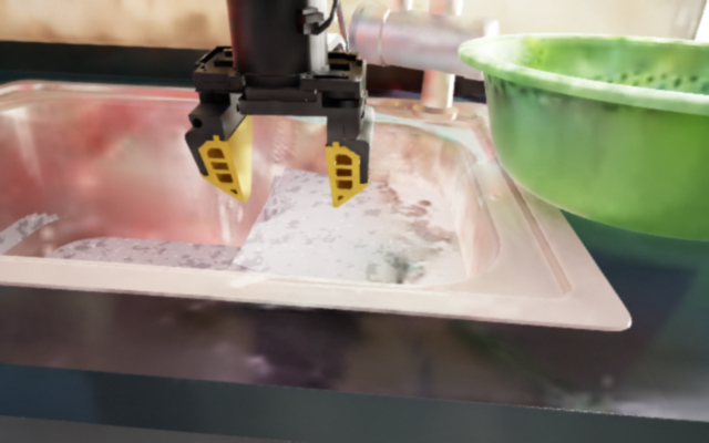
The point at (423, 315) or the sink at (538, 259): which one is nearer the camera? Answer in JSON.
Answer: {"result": "point at (423, 315)"}
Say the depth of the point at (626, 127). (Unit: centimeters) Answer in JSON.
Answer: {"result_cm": 25.4}
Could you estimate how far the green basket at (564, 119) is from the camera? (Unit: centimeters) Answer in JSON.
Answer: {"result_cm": 27.5}
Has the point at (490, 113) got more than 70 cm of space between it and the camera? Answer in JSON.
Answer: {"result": false}
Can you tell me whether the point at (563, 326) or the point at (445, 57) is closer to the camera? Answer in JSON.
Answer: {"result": "point at (563, 326)"}
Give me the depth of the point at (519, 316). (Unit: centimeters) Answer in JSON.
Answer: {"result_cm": 23.1}
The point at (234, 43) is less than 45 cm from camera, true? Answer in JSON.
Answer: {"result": true}
